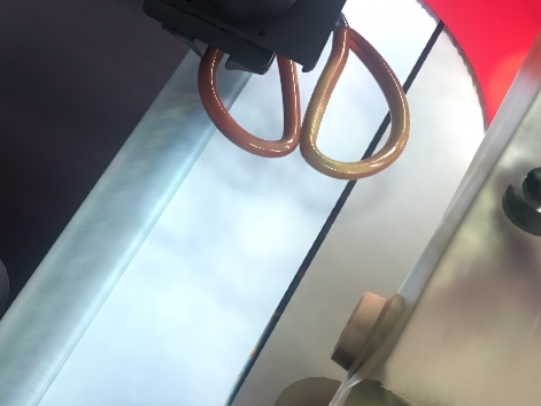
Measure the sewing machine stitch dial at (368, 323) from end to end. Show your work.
Real span ≈ 3.1 cm
Edge pixels: (342, 367), (384, 298)
Span in the image = √((384 - 342)² + (367 - 298)²) = 81 px
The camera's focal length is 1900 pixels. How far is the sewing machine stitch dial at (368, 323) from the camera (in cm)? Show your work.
Depth = focal length × real span / span in the image = 1900 × 3.1 / 81 = 72.7 cm
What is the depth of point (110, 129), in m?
2.097
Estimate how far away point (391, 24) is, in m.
1.172
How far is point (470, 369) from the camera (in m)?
0.691
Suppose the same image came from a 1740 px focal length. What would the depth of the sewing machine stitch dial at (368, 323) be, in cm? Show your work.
Depth = focal length × real span / span in the image = 1740 × 3.1 / 81 = 66.6 cm
